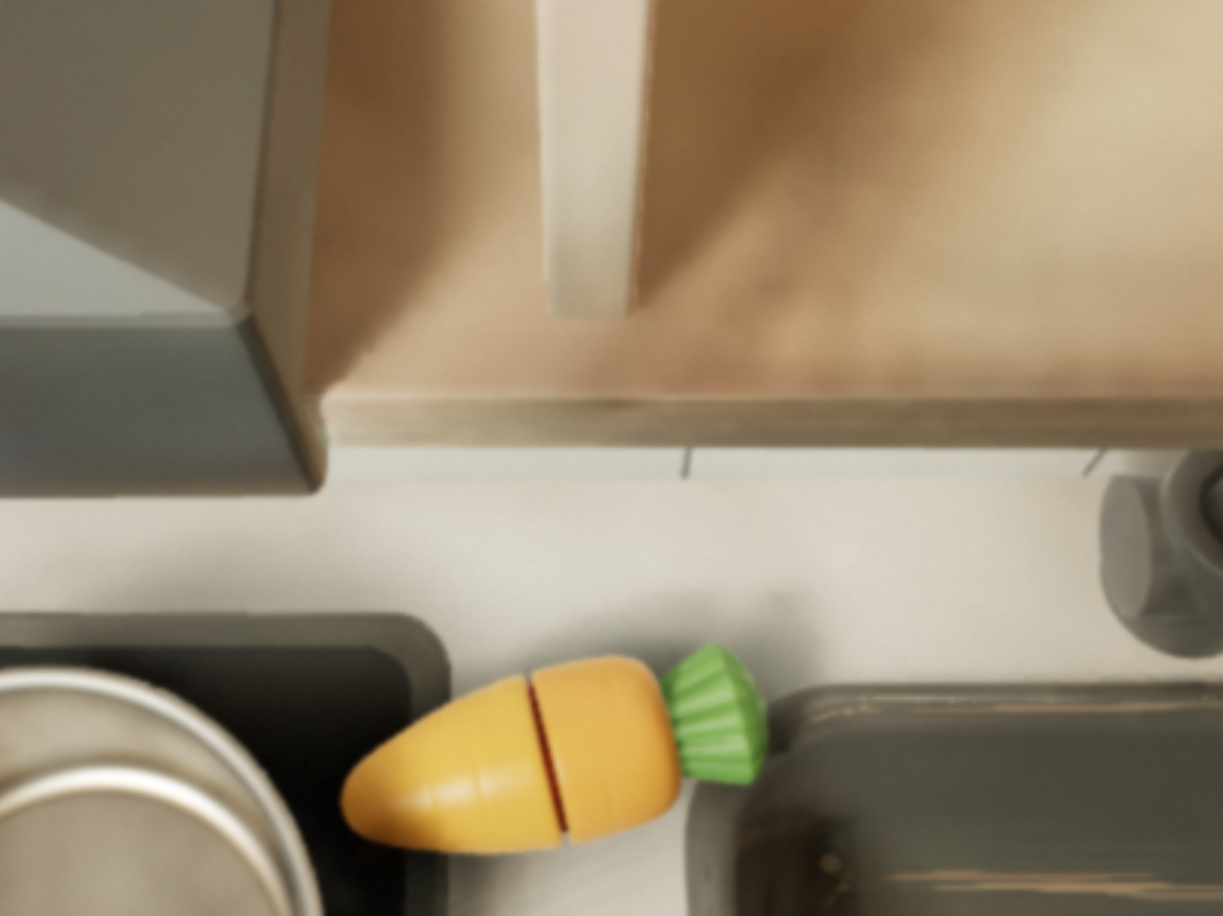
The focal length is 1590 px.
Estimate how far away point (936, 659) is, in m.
0.371
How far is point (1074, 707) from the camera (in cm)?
35.8
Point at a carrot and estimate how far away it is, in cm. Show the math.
Location: (497, 785)
Endpoints: (342, 810), (552, 757)
Size in pixels = √((552 − 342)² + (810 − 757)²) = 217 px
True size ≈ 4.7 cm
Depth = focal length × true size / size in pixels = 1590 × 4.7 / 217 = 34.4 cm
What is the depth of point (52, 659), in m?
0.379
